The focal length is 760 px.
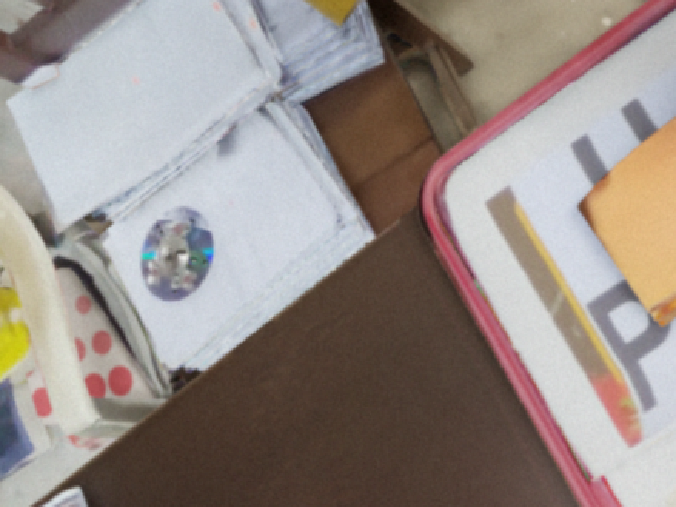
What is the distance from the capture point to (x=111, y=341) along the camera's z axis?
1230 millimetres

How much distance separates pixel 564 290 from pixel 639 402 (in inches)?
3.83

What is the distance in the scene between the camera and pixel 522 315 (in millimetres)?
551

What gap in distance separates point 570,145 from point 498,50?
0.94 meters

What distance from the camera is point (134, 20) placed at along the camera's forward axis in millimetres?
1108

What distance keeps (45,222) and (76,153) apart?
0.30m

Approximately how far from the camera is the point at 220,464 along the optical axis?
701 millimetres

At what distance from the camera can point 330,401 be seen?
2.126 feet

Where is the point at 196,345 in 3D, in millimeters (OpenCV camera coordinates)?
(-157, 117, 1058)

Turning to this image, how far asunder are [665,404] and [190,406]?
41.3 cm

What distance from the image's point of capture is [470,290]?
1.879 ft

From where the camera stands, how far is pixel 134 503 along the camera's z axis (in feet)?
2.45

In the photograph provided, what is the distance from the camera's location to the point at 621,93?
0.52 m

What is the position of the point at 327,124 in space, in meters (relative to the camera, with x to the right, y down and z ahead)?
(-0.001, -0.169, 1.064)

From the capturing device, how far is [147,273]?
1.11 m

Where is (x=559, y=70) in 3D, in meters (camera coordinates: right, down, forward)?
(0.162, -0.135, 0.542)
